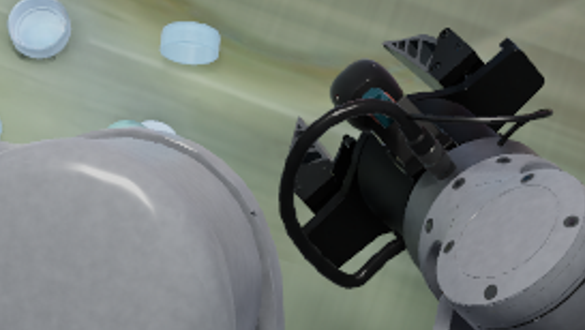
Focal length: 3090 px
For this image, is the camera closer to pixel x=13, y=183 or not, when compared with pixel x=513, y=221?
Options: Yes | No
Yes
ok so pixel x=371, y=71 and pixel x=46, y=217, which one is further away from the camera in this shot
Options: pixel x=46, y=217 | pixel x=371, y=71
pixel x=371, y=71
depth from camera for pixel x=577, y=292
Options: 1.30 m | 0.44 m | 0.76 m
1.30 m
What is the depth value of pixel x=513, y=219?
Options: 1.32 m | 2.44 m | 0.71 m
1.32 m
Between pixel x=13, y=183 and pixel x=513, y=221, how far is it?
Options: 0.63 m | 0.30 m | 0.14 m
0.30 m
